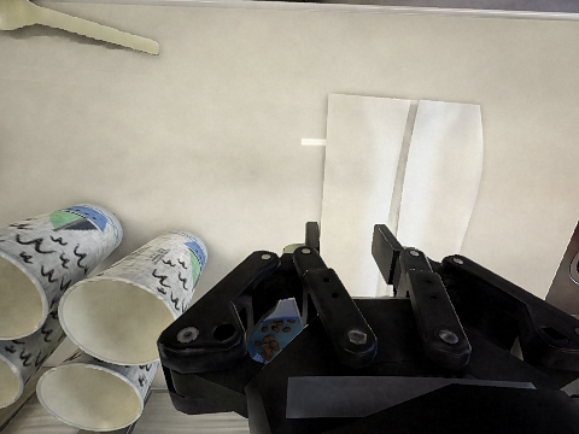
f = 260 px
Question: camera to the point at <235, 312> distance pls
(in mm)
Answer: Depth: 87 mm.

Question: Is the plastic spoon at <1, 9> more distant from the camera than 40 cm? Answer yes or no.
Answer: no

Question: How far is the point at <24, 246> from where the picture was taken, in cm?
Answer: The depth is 21.6 cm.

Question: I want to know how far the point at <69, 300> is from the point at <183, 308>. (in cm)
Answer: The distance is about 8.0 cm.

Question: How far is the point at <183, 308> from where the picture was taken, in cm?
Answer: 23.7 cm or so.

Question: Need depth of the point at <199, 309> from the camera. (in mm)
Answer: Looks like 89 mm.

